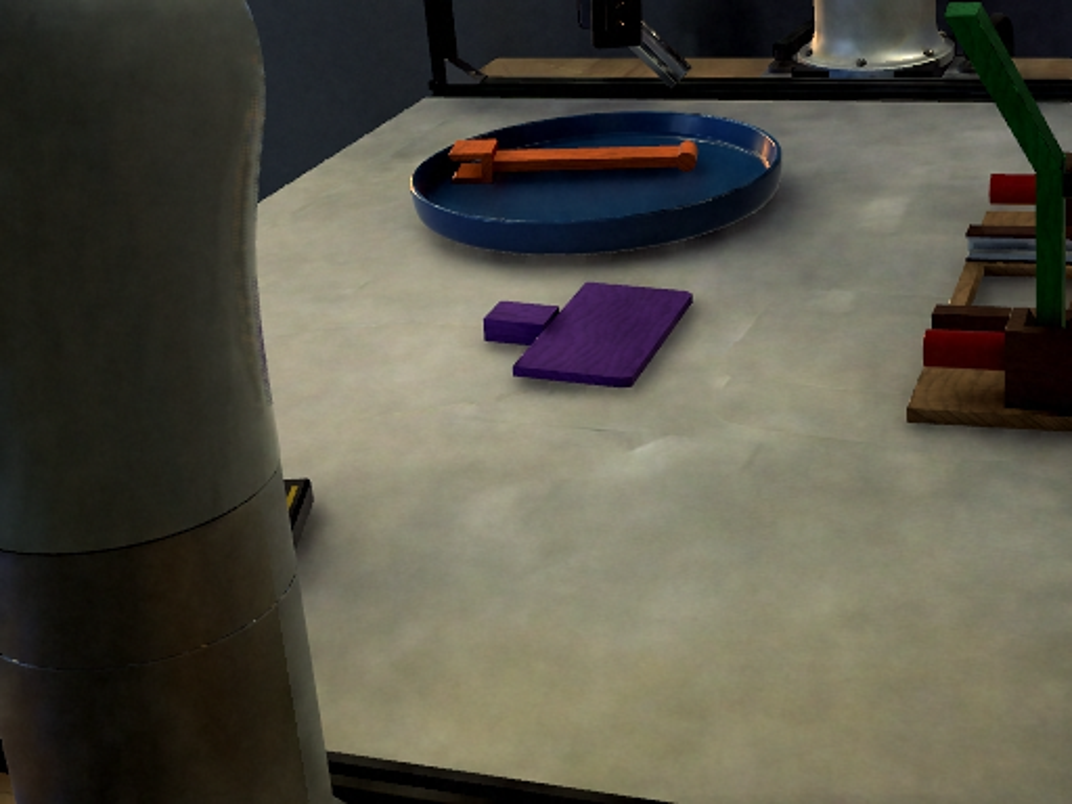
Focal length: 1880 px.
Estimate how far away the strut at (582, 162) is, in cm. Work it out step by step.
Actual span ≈ 14.9 cm
Edge pixels: (481, 162), (697, 162)
Span in the image = 697 - 481 = 216 px
Depth = focal length · actual span / span in the image = 1880 · 14.9 / 216 = 129.7 cm
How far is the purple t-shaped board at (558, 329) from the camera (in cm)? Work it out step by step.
Actual span ≈ 10.4 cm
Edge pixels: (484, 323), (665, 340)
Span in the image = √((665 - 484)² + (340 - 323)²) = 182 px
Depth = focal length · actual span / span in the image = 1880 · 10.4 / 182 = 107.4 cm
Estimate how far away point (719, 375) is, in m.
0.994
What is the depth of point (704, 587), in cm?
79.1
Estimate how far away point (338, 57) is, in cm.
222.9
